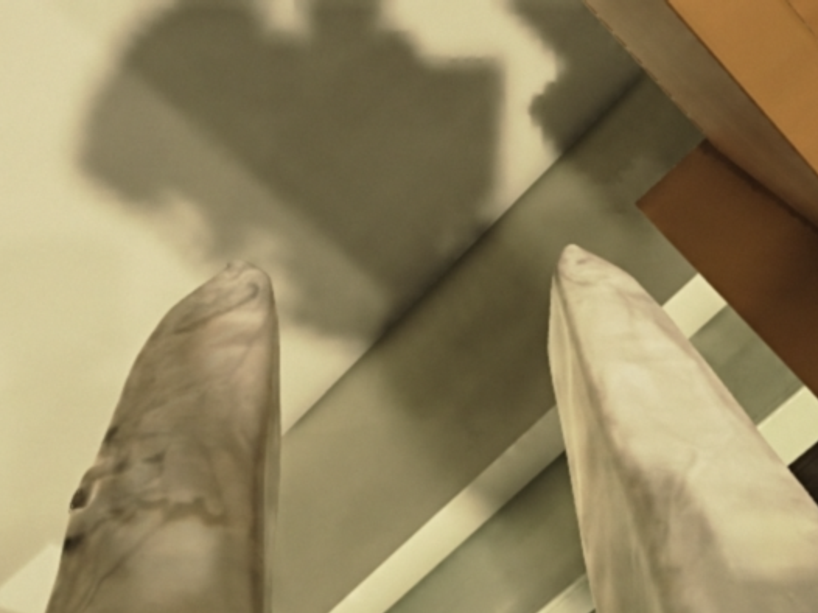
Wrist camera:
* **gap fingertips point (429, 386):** 335 millimetres
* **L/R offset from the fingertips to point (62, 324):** left by 115 millimetres
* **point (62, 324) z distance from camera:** 513 millimetres
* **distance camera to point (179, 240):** 498 millimetres
